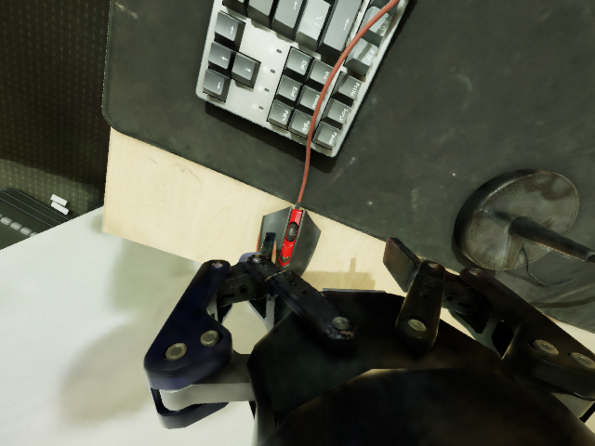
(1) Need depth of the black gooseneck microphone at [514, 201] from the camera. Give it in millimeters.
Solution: 230
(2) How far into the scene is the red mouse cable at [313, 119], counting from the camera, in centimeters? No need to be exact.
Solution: 17
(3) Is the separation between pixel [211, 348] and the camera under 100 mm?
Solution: Yes.
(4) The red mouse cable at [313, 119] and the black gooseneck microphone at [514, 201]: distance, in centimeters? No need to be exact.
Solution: 23
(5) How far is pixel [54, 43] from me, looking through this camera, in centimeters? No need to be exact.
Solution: 78
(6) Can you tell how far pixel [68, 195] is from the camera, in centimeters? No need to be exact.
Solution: 101
